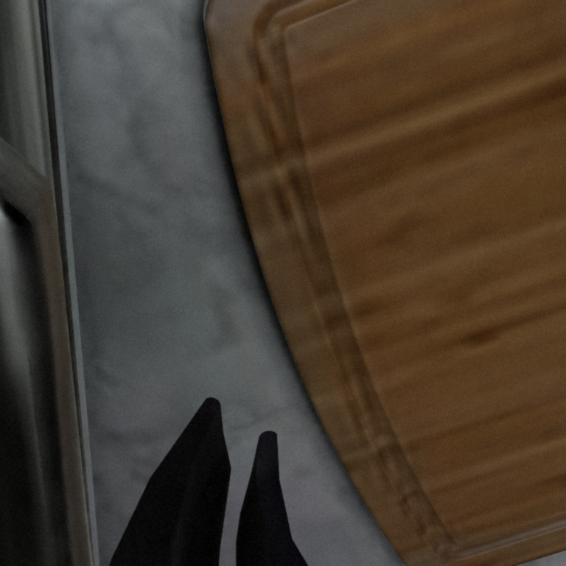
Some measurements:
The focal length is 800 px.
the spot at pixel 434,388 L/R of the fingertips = right
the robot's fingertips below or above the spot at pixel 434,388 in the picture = below
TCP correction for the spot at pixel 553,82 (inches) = right: 4.6, then up: 0.1
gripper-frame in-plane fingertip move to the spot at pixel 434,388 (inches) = right: 3.5, then down: 4.9
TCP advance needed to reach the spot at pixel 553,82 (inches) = 8.4
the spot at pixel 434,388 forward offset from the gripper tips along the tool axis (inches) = 8.4
